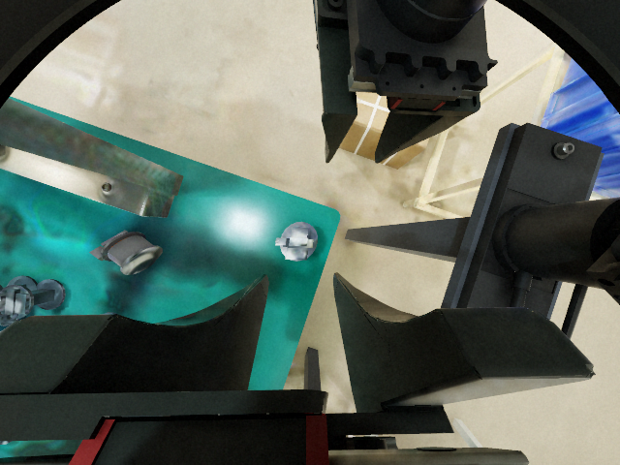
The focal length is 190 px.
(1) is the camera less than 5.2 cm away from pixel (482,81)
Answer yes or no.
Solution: no
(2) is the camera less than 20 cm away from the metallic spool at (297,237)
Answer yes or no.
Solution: yes
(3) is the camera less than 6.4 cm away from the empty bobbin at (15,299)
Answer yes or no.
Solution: no
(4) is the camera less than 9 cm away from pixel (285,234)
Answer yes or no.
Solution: no
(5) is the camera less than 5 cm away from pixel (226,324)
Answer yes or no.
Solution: no
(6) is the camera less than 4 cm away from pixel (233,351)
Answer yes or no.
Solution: no
